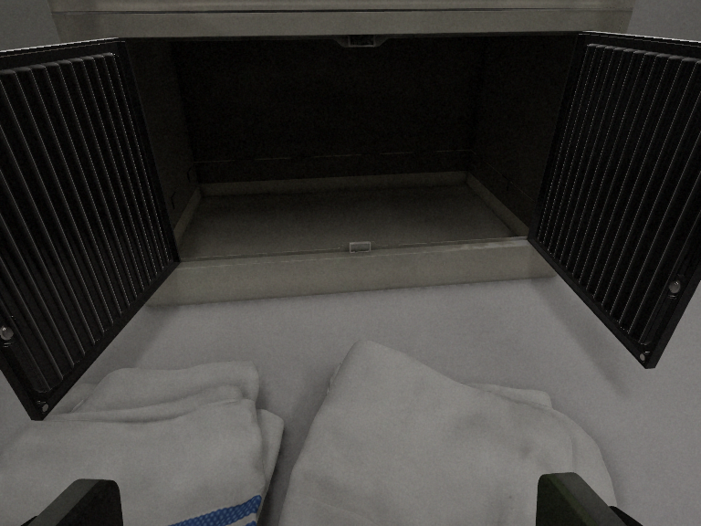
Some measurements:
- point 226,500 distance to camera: 22.8 cm
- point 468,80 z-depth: 63.7 cm
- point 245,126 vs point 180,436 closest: Point 180,436
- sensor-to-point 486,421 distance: 26.7 cm
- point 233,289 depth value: 44.1 cm
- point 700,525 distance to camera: 25.3 cm
